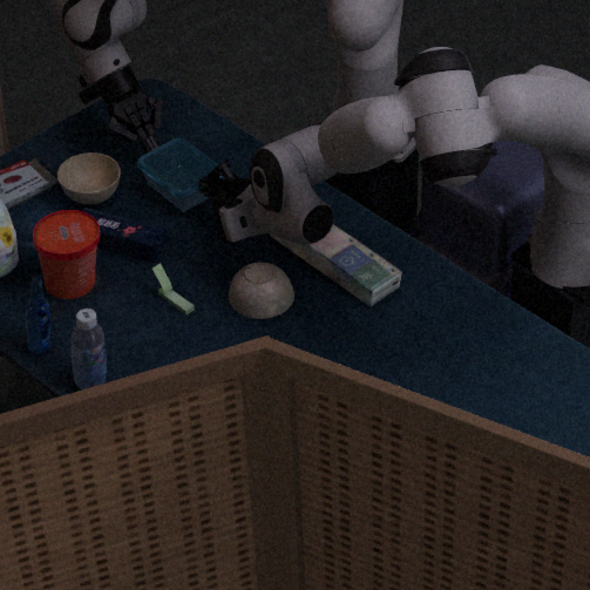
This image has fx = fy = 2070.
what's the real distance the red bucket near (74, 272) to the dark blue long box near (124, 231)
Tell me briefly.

~0.16 m

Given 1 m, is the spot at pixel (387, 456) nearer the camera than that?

No

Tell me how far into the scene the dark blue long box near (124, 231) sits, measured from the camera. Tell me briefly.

Roughly 3.71 m from the viewpoint.

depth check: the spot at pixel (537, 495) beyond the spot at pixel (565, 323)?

No

